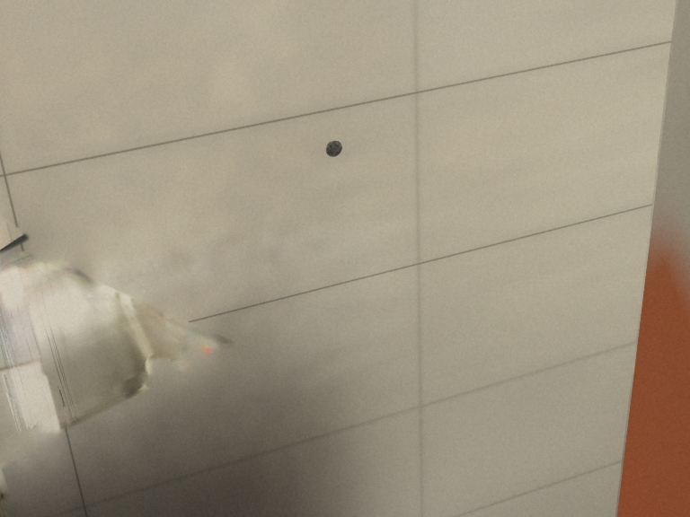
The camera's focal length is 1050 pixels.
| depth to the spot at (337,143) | 5 feet |
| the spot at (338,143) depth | 5 feet |
